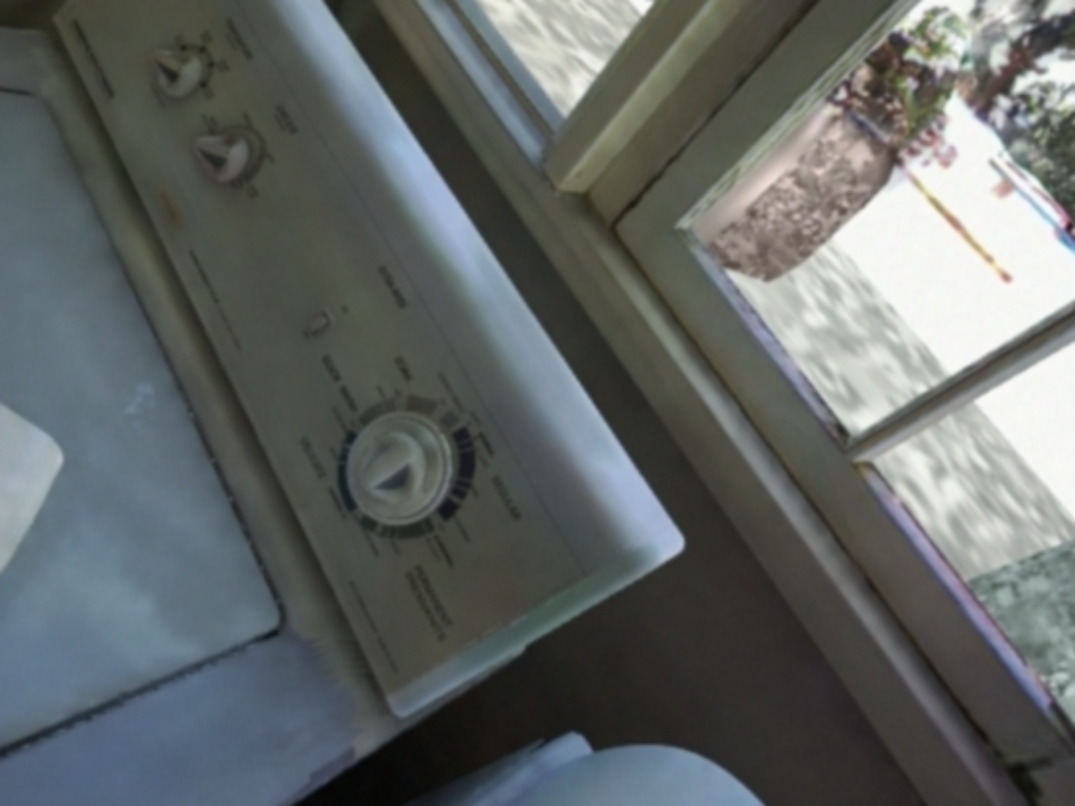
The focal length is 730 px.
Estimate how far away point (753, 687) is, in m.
0.637
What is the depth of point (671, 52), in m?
0.592
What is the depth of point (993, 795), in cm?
50.9
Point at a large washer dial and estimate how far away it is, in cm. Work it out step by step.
Location: (378, 476)
Endpoints: (397, 418), (397, 518)
Apparent size = 518 - 418 = 100 px
True size: about 6.5 cm
Distance from the camera = focal length * true size / apparent size = 730 * 6.5 / 100 = 47.5 cm
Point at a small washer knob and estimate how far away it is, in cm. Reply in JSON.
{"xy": [219, 158], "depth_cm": 55.2}
